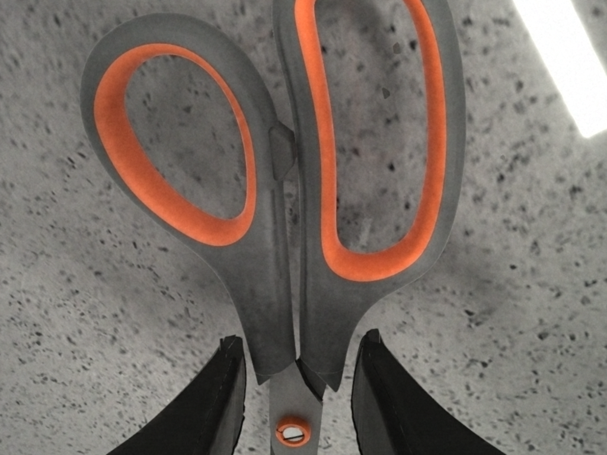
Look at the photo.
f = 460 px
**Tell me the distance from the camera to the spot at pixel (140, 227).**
16.5cm

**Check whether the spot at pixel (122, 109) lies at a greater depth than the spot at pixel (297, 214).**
no

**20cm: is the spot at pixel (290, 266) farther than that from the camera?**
no

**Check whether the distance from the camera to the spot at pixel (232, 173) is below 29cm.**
yes

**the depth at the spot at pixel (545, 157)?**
13.2cm

